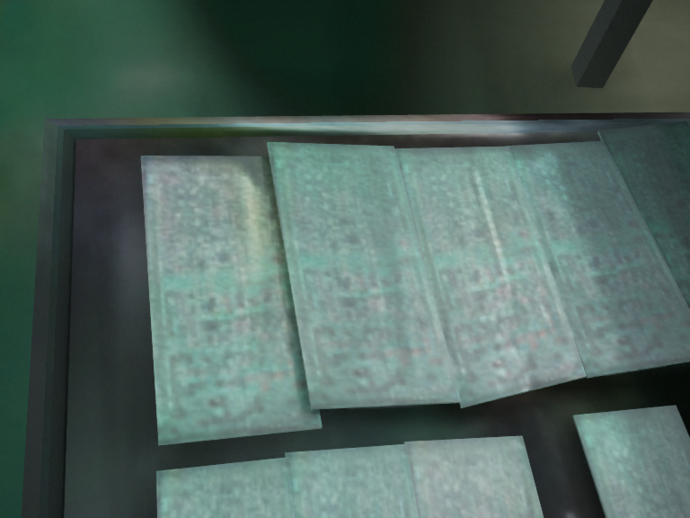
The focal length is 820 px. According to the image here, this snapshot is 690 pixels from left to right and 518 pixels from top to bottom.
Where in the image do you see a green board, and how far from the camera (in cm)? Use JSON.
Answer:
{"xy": [384, 294], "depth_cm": 40.3}

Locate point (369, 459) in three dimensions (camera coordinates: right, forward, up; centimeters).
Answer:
(1.1, 36.3, -8.8)

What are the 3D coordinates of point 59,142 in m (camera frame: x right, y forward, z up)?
(-0.156, 0.451, 0.064)

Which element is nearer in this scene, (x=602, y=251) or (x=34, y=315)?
(x=34, y=315)

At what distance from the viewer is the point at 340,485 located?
1.162ft

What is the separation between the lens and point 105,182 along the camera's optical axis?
17.52 inches

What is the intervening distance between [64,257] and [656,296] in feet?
0.996

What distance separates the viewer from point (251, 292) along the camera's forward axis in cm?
39.3

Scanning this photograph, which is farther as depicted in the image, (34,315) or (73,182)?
(73,182)

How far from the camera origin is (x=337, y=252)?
0.410 m

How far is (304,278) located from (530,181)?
0.149 m

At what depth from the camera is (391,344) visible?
15.28 inches

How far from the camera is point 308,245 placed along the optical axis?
1.340 feet

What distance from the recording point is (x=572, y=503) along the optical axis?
385 millimetres

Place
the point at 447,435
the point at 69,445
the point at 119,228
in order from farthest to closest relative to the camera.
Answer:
1. the point at 119,228
2. the point at 447,435
3. the point at 69,445

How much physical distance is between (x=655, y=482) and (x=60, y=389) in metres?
0.278

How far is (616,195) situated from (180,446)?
0.894 feet

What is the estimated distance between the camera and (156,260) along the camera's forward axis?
0.390 meters
